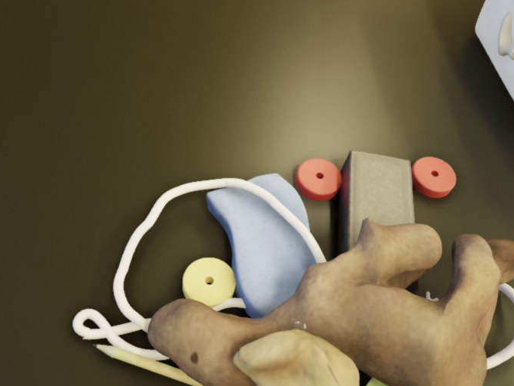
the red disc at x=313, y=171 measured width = 3.6 centimeters
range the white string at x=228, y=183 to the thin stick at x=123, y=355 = 14.1 centimeters
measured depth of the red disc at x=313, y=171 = 40.3 centimeters
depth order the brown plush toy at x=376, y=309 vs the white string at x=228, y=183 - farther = the white string
